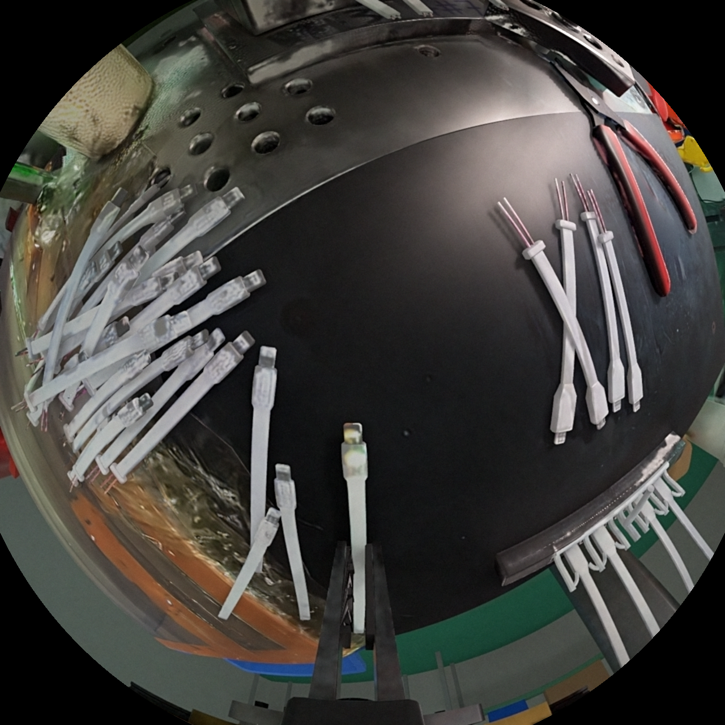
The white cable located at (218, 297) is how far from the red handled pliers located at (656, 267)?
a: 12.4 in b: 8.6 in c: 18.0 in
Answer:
b
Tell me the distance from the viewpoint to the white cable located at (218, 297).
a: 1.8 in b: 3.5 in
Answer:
b
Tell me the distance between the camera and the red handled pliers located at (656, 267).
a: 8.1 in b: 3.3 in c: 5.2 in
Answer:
b
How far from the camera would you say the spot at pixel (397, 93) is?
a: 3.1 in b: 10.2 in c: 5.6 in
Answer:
a
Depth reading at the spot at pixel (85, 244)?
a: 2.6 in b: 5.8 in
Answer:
a
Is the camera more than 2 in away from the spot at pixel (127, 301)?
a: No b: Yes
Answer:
b
